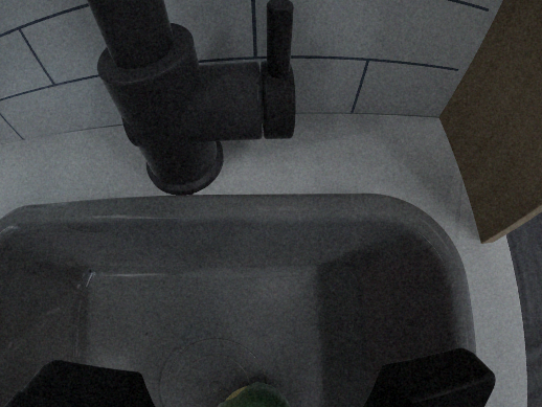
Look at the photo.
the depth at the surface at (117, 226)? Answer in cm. ~12.6 cm
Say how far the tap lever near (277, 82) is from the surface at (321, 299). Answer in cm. ~13.0 cm
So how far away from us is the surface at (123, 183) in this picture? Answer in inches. ~5.4 in
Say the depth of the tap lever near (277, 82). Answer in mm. ~95 mm
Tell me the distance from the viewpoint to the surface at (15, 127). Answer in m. ~0.137 m
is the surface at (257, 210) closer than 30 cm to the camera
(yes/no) yes
